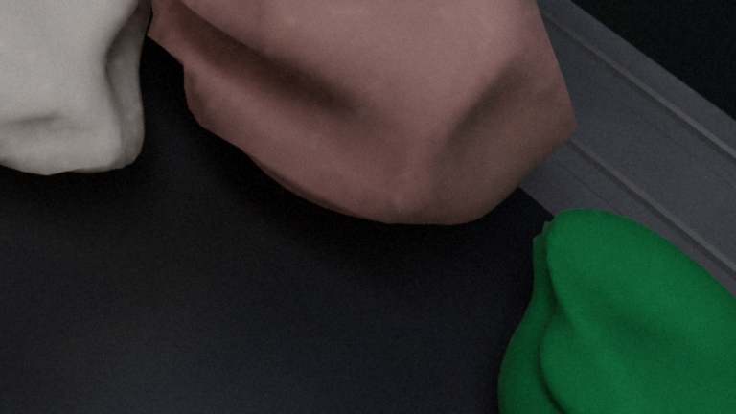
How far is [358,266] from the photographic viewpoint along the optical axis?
0.35m

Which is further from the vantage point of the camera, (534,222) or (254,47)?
(534,222)

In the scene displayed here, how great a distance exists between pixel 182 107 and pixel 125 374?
8.9 centimetres

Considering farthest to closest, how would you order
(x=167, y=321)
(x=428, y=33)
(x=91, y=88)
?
(x=167, y=321)
(x=91, y=88)
(x=428, y=33)

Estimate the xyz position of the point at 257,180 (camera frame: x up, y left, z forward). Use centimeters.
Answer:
(0.7, 3.1, 37.3)

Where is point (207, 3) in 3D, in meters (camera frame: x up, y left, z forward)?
(0.043, 0.034, 0.283)

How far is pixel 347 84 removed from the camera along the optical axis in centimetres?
27.5

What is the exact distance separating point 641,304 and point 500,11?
0.07 m

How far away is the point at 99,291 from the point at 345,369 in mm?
69

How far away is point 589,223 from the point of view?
0.985ft

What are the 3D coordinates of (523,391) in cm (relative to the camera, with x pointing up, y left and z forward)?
(-4.0, -3.4, 29.4)

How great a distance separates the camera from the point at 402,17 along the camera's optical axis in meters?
0.27

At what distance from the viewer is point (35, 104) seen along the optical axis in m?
0.32

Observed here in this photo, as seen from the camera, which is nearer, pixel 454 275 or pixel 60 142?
pixel 60 142

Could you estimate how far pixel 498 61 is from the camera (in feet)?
0.88

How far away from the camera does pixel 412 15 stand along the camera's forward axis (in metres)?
0.27

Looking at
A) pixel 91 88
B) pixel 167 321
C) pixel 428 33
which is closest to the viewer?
pixel 428 33

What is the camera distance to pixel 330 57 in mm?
270

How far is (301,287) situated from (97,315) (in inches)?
2.08

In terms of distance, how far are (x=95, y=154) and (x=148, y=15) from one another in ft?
0.18

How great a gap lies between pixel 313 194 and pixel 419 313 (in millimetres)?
53

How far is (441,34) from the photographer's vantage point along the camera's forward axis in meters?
0.27
